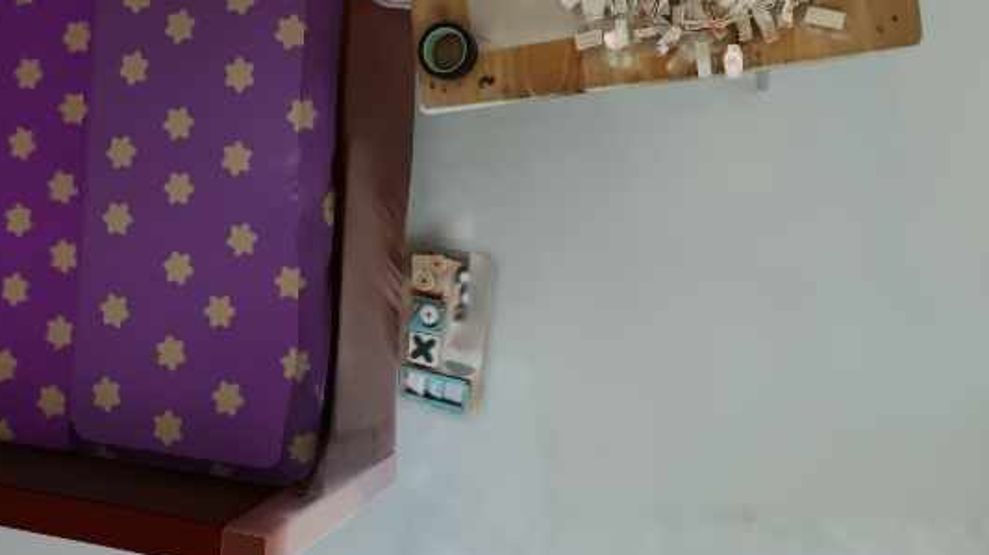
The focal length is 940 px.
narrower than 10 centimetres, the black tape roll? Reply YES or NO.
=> YES
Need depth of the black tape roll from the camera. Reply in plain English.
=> From the lens, the black tape roll is about 85 centimetres away.
